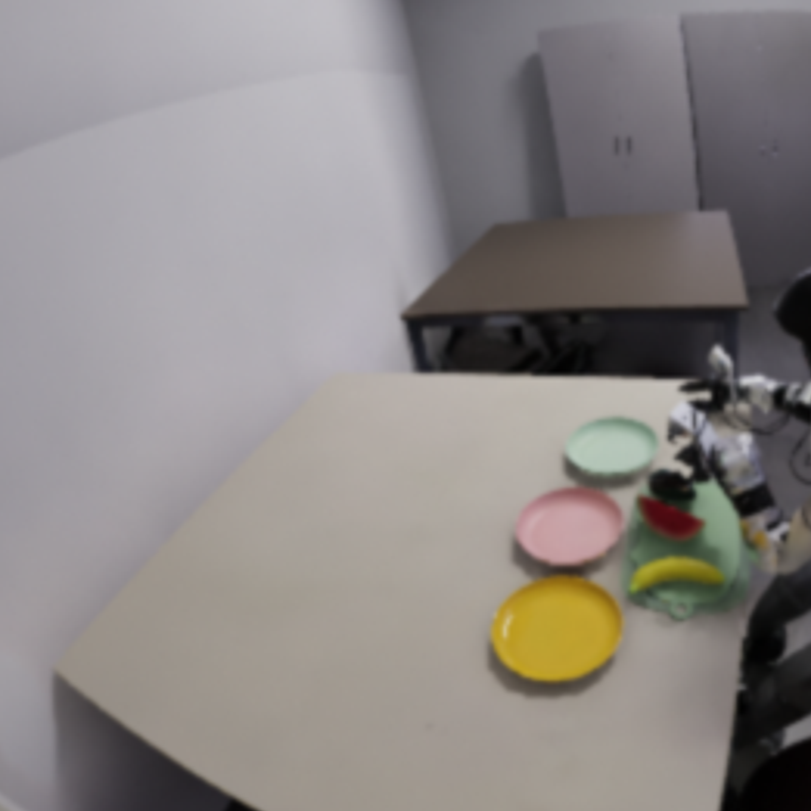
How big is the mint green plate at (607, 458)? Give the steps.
Physical size ~ 19.4 cm
Edge pixels: (565, 447), (657, 447)
Apparent size = 657 - 565 = 92 px
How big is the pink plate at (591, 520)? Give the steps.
Physical size ~ 19.6 cm
Edge pixels: (515, 526), (624, 526)
Apparent size = 624 - 515 = 109 px
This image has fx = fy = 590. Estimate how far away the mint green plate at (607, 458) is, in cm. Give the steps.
Depth = focal length * physical size / apparent size = 590 * 19.4 / 92 = 124.4 cm
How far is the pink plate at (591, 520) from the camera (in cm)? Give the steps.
Depth = focal length * physical size / apparent size = 590 * 19.6 / 109 = 106.1 cm
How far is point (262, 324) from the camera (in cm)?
150.1
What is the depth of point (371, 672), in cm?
83.3
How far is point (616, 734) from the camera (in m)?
0.68
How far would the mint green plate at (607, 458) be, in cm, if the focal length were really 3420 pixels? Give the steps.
Depth = focal length * physical size / apparent size = 3420 * 19.4 / 92 = 721.2 cm
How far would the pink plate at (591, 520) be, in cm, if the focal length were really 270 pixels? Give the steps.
Depth = focal length * physical size / apparent size = 270 * 19.6 / 109 = 48.6 cm
